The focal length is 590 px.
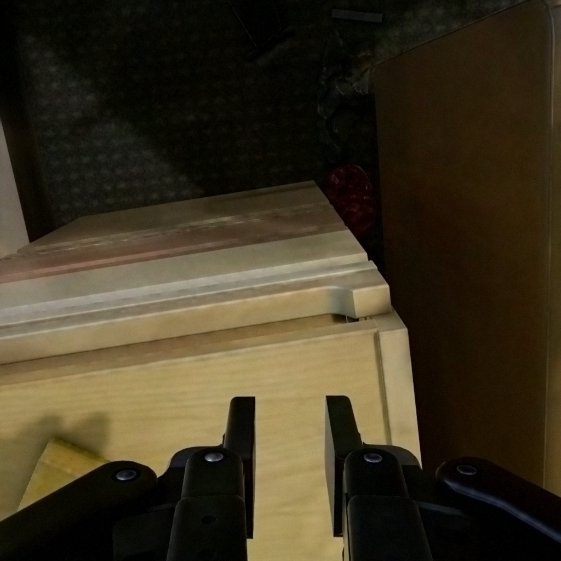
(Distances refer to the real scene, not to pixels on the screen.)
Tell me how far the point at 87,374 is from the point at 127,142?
754mm

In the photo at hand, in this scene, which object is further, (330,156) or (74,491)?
(330,156)

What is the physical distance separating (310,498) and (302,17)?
2.731 ft

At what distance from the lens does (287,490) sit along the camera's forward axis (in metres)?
0.368

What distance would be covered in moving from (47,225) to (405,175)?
25.01 inches

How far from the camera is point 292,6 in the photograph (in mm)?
970

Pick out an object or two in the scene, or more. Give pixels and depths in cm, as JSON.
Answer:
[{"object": "crumpled plastic bag", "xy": [348, 94], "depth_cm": 100.4}]

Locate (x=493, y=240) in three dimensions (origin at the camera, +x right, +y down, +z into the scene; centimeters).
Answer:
(16.6, -3.1, 45.8)

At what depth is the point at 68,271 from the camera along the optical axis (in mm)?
548

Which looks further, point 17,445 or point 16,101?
point 16,101

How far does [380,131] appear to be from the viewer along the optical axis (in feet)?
2.905

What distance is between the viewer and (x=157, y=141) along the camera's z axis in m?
1.023

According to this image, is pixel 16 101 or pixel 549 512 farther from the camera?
pixel 16 101

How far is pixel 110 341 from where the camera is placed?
38.1cm

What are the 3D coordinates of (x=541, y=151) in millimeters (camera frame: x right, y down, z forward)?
(159, -79, 360)

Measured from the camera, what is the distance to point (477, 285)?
20.03 inches

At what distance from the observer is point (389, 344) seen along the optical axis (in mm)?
339

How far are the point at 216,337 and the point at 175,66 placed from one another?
73.7cm
